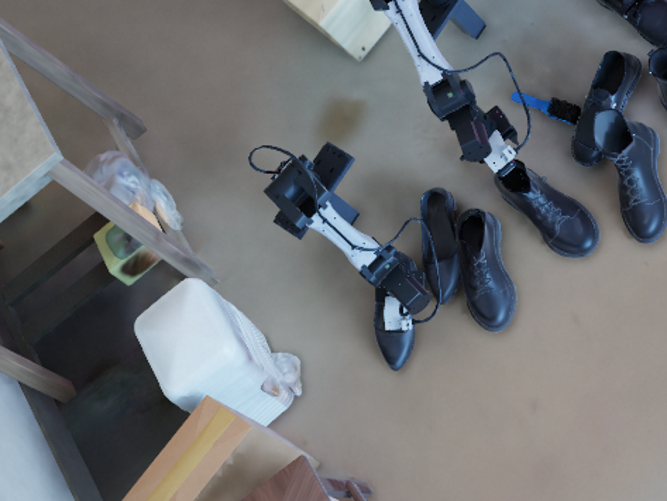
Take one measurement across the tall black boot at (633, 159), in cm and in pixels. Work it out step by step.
Physical size ≈ 29.2 cm
Edges: (610, 100), (662, 233)
Size in the image = √((662 − 610)² + (233 − 100)²) = 143 px
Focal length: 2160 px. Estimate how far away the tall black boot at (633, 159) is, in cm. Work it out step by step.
Distance from the camera = focal length × physical size ÷ size in the image = 2160 × 29.2 ÷ 143 = 441.1 cm
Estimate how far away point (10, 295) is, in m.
4.992
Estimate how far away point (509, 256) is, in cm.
456.0
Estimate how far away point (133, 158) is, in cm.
493.3
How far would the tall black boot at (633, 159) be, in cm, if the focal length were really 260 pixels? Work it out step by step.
Distance from the camera = focal length × physical size ÷ size in the image = 260 × 29.2 ÷ 143 = 53.1 cm
